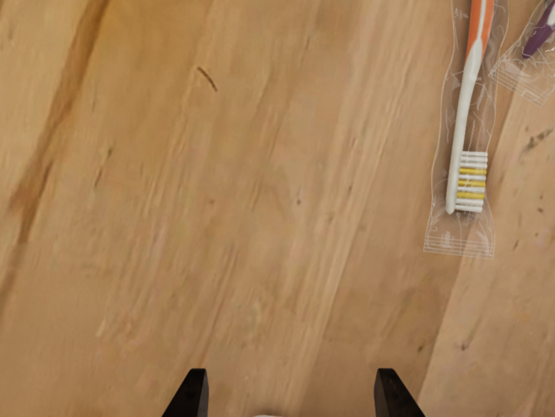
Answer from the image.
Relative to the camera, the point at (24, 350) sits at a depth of 23.1 cm.
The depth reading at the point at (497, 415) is 22.1 cm.
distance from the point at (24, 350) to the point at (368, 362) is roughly 15.5 cm
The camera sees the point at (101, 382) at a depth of 22.9 cm.
